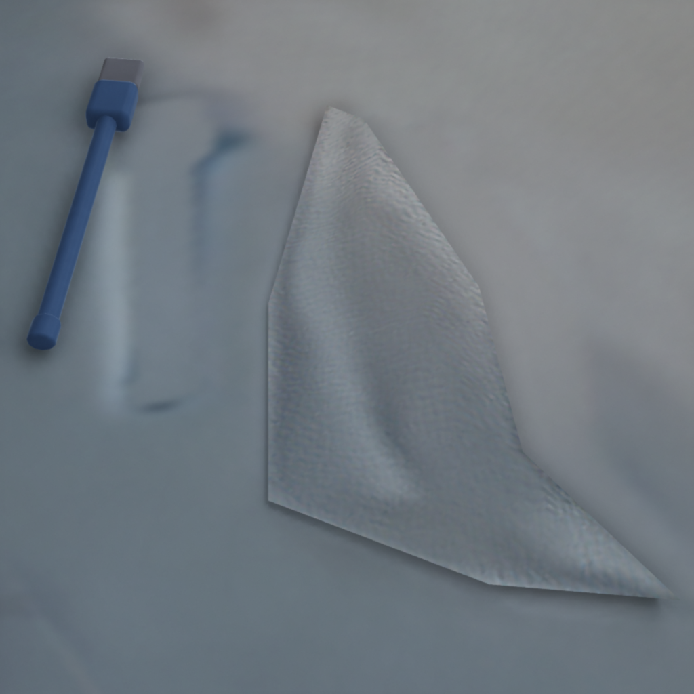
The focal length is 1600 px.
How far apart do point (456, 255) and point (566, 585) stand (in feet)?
0.32

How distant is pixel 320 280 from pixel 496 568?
0.10 metres

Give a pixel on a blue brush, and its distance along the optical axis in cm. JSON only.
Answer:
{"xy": [107, 115], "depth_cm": 45.8}

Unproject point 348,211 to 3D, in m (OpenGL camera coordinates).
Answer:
(0.000, 0.037, -0.433)

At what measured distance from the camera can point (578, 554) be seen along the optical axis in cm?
36.3

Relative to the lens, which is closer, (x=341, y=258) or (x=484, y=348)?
(x=484, y=348)

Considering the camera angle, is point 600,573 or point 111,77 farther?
point 111,77

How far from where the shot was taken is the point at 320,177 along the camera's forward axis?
449 millimetres

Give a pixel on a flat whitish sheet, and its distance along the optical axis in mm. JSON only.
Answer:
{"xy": [410, 444], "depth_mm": 381}

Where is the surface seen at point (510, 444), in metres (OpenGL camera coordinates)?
(0.039, -0.023, -0.377)

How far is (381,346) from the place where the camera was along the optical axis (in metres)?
0.40

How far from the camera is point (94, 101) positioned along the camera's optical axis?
0.46 meters

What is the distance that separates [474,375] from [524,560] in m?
0.05

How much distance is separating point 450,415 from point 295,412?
0.04m

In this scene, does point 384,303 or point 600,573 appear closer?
point 600,573

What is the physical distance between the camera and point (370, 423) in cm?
38.7

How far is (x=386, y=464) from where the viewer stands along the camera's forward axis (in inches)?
14.96

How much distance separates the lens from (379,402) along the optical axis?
390mm

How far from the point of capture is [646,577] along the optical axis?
1.181 ft
